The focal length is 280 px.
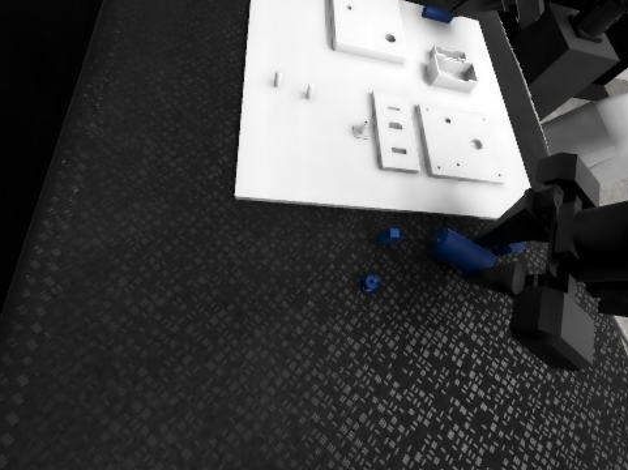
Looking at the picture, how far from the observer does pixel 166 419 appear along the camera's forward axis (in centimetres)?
21.2

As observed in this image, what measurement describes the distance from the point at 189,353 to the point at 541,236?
0.339 meters

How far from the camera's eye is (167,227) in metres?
0.264

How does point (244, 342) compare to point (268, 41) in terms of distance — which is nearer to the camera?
point (244, 342)

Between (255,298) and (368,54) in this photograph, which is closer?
(255,298)

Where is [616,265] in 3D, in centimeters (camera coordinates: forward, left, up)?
(18.6, -20.9, -2.2)

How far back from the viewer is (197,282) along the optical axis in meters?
0.252

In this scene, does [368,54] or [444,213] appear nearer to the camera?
[444,213]

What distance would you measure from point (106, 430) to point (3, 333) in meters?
0.102

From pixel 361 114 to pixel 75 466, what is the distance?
1.359 ft

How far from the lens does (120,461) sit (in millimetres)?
199

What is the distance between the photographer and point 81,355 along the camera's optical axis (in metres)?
0.216

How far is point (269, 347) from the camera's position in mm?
244

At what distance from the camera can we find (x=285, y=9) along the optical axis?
1.294 ft

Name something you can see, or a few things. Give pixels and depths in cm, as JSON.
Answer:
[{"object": "white task board", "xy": [385, 115], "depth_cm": 35.4}, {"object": "large blue cylinder", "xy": [448, 247], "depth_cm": 28.5}]

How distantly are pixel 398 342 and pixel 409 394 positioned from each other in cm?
4.6

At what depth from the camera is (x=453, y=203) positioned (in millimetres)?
337

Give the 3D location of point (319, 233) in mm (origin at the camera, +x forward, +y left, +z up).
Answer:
(294, -6, 1)
